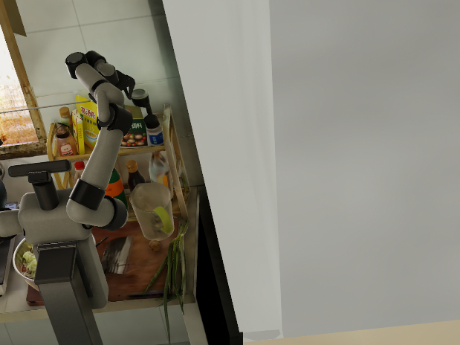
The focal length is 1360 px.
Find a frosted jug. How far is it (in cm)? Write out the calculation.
Pixel: (148, 200)
Edges: (134, 213), (172, 210)
Size in pixels = sqrt((172 - 134)^2 + (213 - 210)^2) = 38 px
True size ≈ 12.5 cm
Distance from the camera = focal length * true size / size in pixels = 1360 * 12.5 / 38 = 447.4 cm
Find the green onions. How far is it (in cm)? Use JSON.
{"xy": [175, 297], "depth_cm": 430.9}
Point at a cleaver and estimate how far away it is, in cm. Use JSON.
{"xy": [119, 251], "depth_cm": 449.3}
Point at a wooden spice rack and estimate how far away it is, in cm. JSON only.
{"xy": [177, 203], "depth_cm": 464.6}
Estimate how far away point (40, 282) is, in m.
3.856
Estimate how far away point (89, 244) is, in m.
3.978
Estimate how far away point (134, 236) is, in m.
4.539
